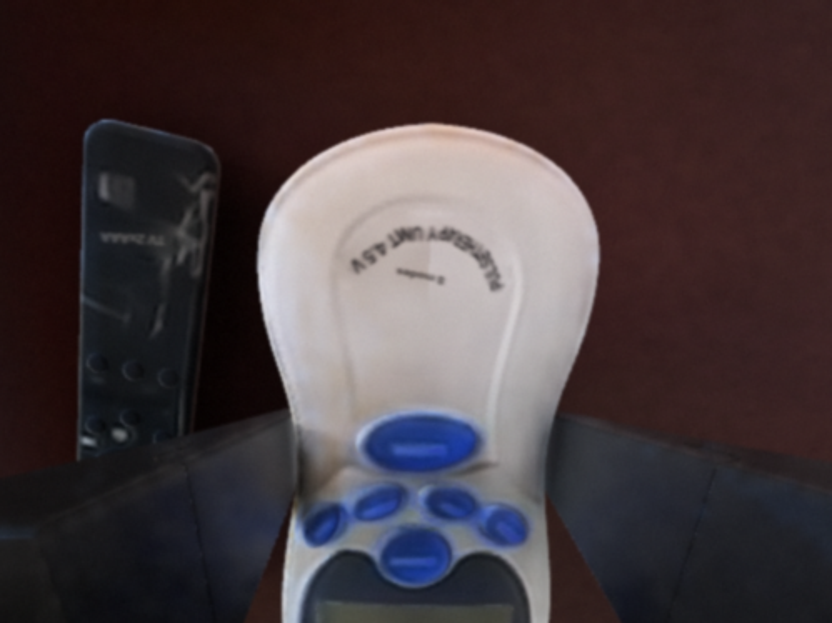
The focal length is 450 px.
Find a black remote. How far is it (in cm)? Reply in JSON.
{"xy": [159, 312], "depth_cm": 12.9}
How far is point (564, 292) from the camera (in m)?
0.080
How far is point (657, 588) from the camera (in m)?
0.066
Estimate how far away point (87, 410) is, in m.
0.139
